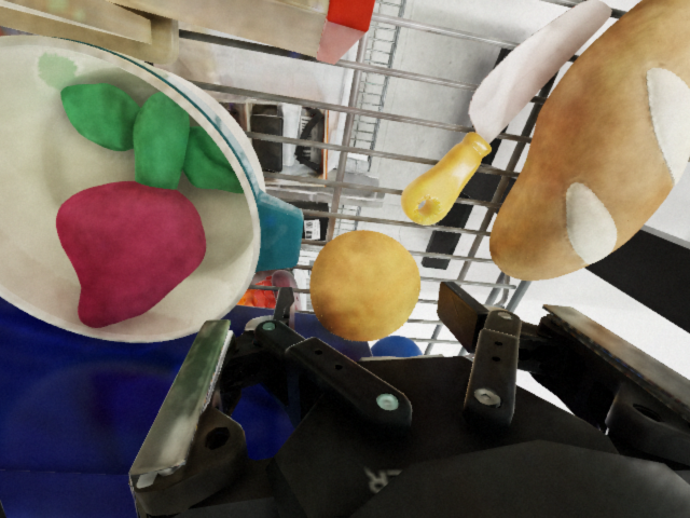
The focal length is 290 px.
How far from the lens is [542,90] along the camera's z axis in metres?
0.168

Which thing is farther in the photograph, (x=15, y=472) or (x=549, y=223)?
(x=549, y=223)

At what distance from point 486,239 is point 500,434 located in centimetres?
110.8

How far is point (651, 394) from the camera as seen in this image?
87 millimetres

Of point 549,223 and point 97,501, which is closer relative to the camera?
point 97,501

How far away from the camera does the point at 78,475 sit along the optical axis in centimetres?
8.9

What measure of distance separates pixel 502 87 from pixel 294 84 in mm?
439

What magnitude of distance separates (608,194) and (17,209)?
0.903 ft

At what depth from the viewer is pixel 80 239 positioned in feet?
0.387

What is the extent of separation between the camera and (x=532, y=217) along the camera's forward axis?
15.9 cm

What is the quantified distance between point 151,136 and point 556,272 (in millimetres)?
218

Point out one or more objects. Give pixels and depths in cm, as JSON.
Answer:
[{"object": "dark pink toy vegetable", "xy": [120, 253], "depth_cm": 12.1}, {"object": "brown toy bread loaf", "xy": [624, 128], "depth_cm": 12.9}, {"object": "yellow-orange toy fruit", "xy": [347, 273], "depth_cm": 14.5}, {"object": "toy knife", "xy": [530, 73], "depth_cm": 15.4}]

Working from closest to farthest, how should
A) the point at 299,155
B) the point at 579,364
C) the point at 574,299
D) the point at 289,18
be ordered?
the point at 289,18 → the point at 579,364 → the point at 299,155 → the point at 574,299

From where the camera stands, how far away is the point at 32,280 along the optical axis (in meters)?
0.130

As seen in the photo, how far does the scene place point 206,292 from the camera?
0.542ft

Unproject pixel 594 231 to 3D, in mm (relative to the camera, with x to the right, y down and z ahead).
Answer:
(115, -13, 146)

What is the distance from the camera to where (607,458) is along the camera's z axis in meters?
0.043

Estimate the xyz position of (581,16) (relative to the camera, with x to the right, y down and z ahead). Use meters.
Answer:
(0.110, -0.115, 0.147)
